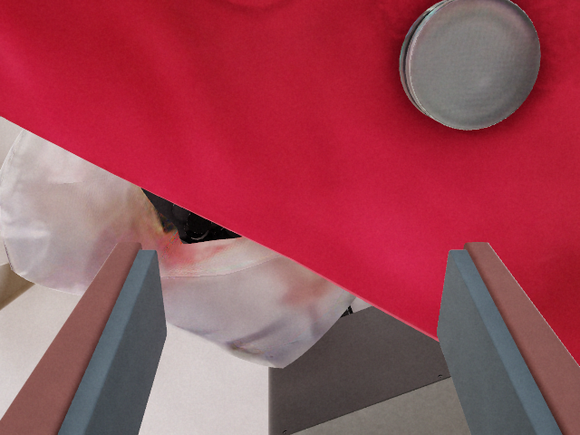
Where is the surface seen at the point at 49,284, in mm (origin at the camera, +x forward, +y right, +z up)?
(537, -222, -62)

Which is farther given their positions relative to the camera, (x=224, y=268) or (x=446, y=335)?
(x=224, y=268)

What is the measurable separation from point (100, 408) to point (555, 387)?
0.186 ft

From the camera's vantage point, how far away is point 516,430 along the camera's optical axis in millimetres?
72

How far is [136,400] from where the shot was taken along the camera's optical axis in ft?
0.293

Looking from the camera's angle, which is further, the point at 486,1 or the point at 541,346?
the point at 486,1

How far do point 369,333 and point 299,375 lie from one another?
10.1 centimetres

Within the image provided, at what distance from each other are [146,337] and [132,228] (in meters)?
0.520

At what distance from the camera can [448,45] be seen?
143 millimetres

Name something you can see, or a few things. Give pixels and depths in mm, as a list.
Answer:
- grey disc [460, 41]: 143 mm

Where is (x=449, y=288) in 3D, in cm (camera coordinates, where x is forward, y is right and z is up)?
(10.2, 2.8, -1.3)

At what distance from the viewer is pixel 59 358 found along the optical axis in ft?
0.251

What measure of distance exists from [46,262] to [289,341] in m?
0.269

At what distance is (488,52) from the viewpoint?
0.144 metres

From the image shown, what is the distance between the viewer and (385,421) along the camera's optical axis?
1.965ft

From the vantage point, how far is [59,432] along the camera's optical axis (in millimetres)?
67

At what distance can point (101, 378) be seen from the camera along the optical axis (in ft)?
0.244

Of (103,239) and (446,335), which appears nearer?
(446,335)
